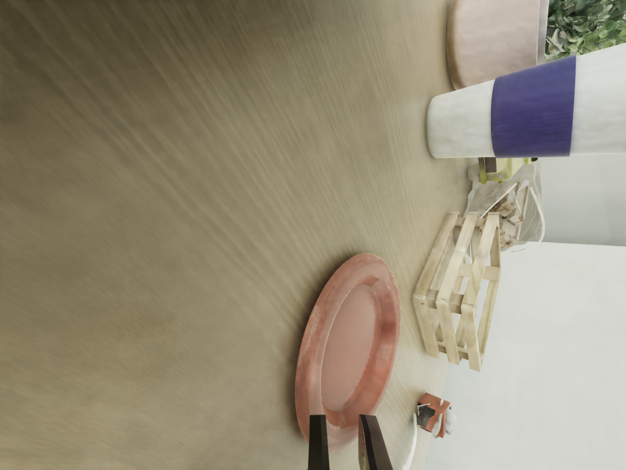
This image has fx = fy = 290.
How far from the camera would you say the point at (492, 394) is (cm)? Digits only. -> 48.4
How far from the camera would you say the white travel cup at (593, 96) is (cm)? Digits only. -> 22.5
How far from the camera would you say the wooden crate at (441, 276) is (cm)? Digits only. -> 38.8
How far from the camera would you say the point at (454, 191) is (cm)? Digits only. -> 42.6
